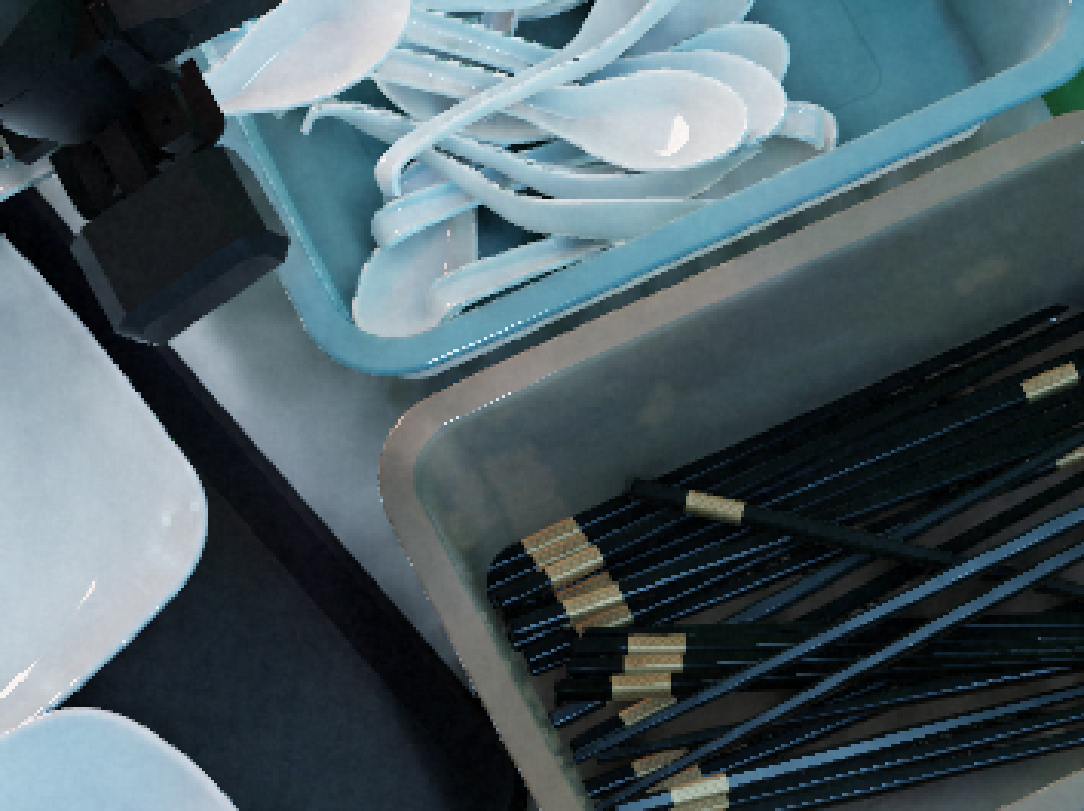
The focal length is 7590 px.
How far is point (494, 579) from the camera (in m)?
2.618
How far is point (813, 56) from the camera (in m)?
2.706
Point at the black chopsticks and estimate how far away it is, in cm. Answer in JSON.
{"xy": [696, 466], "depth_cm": 263.8}
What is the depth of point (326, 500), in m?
2.639
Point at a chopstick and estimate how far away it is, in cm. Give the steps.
Location: (788, 527)
Endpoints: (631, 488), (953, 563)
Size in pixels = √((953 − 631)² + (563 − 488)²) = 331 px
Actual size ≈ 11.4 cm
Distance from the camera = focal length × actual size ÷ size in pixels = 7590 × 11.4 ÷ 331 = 261.4 cm
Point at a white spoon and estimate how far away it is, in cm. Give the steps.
Location: (699, 108)
Endpoints: (524, 120), (750, 120)
Size in pixels = 750 − 524 = 226 px
Actual size ≈ 8.2 cm
Distance from the camera = focal length × actual size ÷ size in pixels = 7590 × 8.2 ÷ 226 = 275.4 cm
